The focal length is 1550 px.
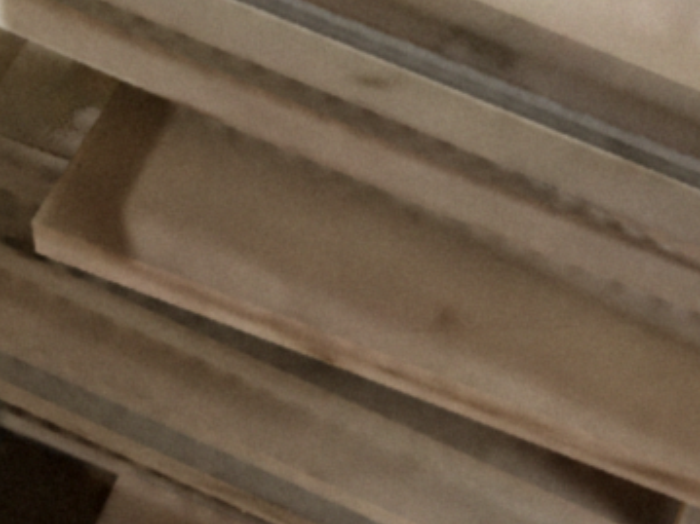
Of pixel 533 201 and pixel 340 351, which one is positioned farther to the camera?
pixel 340 351

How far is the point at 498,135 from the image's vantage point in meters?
0.263

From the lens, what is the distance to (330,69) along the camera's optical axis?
0.265 metres

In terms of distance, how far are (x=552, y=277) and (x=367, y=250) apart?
4.4cm

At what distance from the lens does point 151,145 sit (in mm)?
368

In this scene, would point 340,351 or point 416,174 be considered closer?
point 416,174

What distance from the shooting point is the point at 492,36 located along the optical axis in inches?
9.58

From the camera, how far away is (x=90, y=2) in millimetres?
332

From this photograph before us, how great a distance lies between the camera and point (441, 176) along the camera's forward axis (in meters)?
0.331

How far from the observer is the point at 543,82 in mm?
249

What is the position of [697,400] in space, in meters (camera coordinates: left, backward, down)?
(-0.080, -0.356, 0.032)

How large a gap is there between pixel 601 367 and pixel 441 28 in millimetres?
133

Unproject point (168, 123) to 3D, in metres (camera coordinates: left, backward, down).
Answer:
(0.043, -0.370, -0.033)

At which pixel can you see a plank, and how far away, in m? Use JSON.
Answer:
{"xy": [661, 186], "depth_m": 0.256}

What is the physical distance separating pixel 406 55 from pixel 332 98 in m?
0.073

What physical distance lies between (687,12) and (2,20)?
17.0cm

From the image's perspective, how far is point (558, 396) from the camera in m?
0.353

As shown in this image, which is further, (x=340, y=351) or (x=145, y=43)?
(x=340, y=351)
